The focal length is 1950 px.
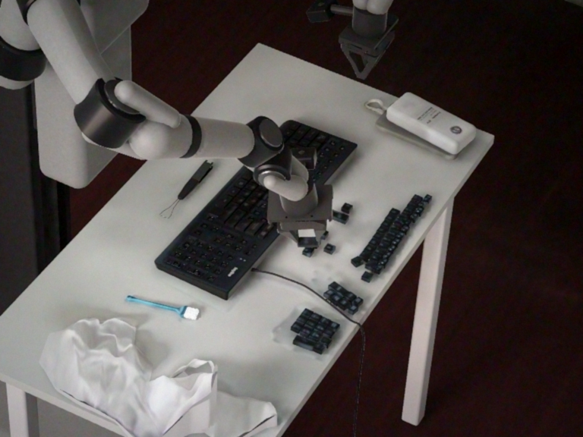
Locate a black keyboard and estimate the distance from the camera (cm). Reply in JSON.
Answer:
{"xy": [212, 260], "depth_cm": 313.6}

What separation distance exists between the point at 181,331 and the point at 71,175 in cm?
34.9

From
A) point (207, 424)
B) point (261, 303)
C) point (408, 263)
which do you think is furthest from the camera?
point (408, 263)

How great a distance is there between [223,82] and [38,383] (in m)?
0.77

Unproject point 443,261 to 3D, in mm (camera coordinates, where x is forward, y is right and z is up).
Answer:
(3584, 280, -79)

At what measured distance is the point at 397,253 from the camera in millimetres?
3188

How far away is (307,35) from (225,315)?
1.81m

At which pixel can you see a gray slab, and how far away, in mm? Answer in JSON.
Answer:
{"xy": [394, 129], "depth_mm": 3393}

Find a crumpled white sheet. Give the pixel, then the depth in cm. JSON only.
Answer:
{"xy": [190, 396], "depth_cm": 290.6}

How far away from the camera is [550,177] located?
4.44 metres

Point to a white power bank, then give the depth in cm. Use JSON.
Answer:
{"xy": [422, 111], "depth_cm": 338.6}

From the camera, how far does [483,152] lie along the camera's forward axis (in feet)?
11.10

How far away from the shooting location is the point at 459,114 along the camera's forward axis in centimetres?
458.4

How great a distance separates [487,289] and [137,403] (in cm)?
141.6

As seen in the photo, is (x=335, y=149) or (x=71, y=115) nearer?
(x=71, y=115)

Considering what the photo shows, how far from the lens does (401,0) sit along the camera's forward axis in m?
4.89

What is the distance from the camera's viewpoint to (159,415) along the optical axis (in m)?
2.90

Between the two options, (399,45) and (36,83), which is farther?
(399,45)

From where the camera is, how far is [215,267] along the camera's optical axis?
3.12 m

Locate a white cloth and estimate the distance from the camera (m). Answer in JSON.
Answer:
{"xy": [112, 372], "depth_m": 2.962}

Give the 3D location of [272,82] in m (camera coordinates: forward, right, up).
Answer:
(3.490, -0.033, 0.244)

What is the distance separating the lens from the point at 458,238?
4.28 metres
